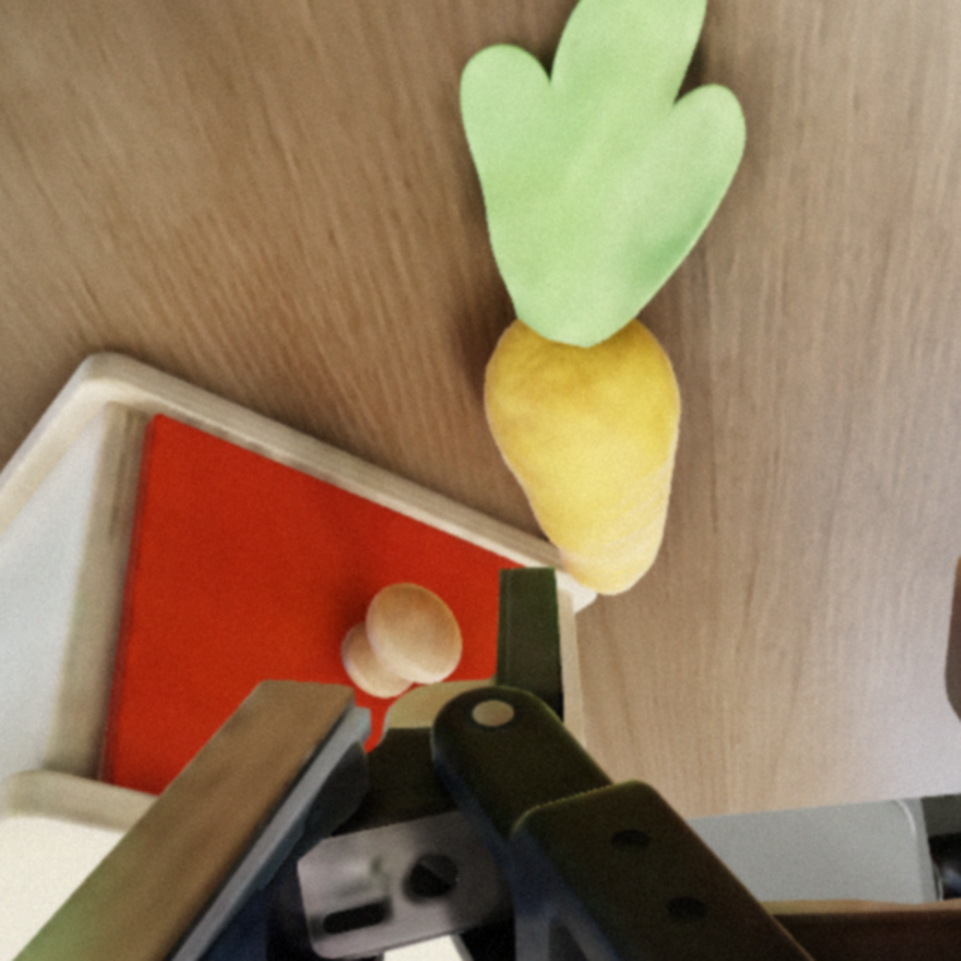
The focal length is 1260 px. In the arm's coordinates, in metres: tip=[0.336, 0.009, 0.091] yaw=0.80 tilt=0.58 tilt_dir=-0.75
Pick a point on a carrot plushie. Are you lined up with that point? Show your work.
Carrot plushie: pixel (594, 259)
Spot straight below the gripper: (675, 166)
Error right in the image: about -0.014 m
Error up in the image: about -0.015 m
Image right, in the arm's axes = (cos(yaw), sin(yaw)) = (cos(0.80), sin(0.80)) = (0.697, 0.717)
Image up, in the arm's axes = (-sin(yaw), cos(yaw)) = (-0.717, 0.697)
Move = error right * image right + error up * image up = -0.014 * (0.697, 0.717) + (-0.015) * (-0.717, 0.697) = (0.001, -0.020) m
New position = tip + move = (0.336, 0.009) + (0.001, -0.020) = (0.337, -0.011) m
Length of the move = sqrt(0.001^2 + (-0.020)^2) = 0.02002 m
Lined up (within 0.02 m)? 0.02002 >= 0.02, so no
